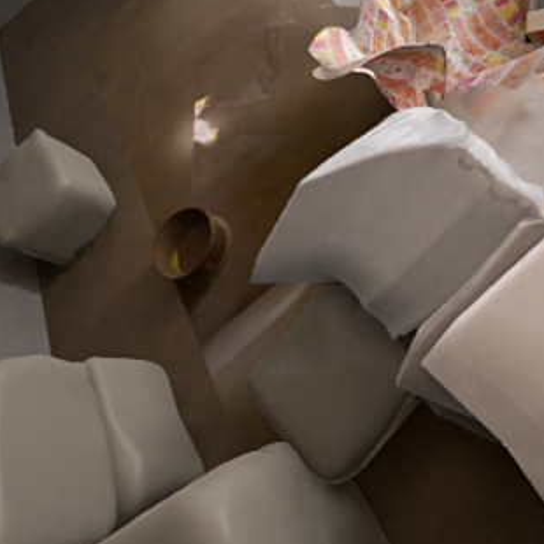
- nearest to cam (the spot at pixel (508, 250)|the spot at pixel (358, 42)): spot at pixel (508, 250)
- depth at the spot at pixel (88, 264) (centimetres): 168.9
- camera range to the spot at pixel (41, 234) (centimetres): 154.0
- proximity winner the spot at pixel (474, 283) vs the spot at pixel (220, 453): spot at pixel (474, 283)
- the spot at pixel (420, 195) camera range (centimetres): 65.0
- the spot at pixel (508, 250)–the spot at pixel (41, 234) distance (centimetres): 153.6
